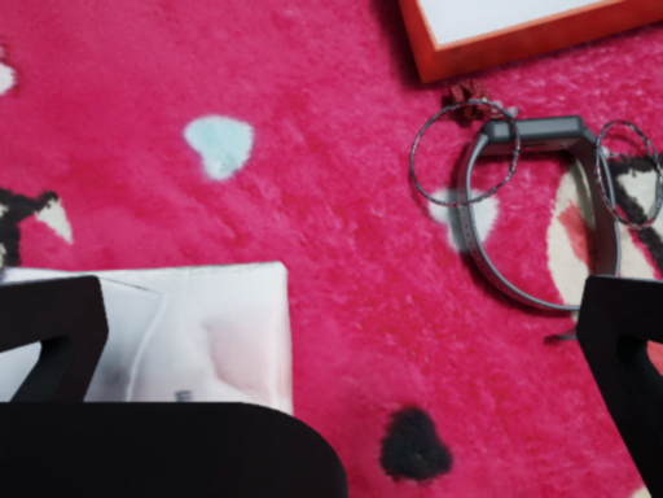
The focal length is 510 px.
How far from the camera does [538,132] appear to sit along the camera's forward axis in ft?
0.70

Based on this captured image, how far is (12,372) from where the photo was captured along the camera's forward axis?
148 mm

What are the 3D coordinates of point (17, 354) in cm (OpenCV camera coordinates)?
(-9.2, 3.1, 15.0)

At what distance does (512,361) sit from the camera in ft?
0.75

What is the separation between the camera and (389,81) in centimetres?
24.2

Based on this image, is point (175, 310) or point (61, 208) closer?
point (175, 310)

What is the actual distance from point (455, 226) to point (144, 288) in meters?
0.14

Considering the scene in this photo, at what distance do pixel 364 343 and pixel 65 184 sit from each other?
157mm

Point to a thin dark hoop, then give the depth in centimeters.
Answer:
[627, 223], 21.6 centimeters

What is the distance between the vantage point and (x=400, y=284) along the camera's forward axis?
0.23 metres

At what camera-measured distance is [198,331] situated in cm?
17.6

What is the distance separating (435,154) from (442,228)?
0.115 feet

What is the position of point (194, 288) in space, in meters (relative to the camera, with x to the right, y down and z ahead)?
(-0.048, 0.014, 0.178)

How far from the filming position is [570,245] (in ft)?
0.77

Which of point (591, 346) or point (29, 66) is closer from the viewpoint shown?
point (591, 346)

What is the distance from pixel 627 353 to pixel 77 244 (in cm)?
22.6

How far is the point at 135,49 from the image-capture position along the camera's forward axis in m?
0.24

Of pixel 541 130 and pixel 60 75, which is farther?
pixel 60 75

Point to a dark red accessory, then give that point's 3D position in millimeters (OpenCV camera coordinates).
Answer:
(478, 90), at (67, -72, 232)
